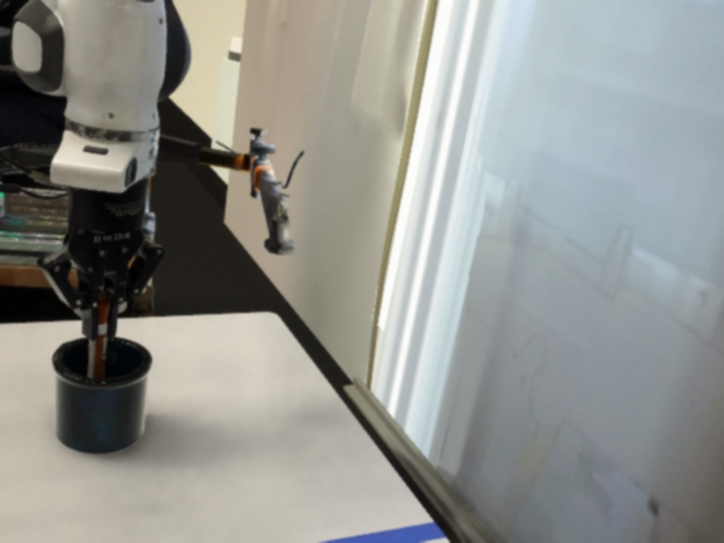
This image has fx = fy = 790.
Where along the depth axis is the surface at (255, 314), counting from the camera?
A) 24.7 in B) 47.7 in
B)

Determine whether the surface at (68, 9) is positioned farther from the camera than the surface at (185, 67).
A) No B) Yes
A)

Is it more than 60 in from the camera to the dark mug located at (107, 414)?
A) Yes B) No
B)

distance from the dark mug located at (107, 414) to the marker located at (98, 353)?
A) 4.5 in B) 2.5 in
B)

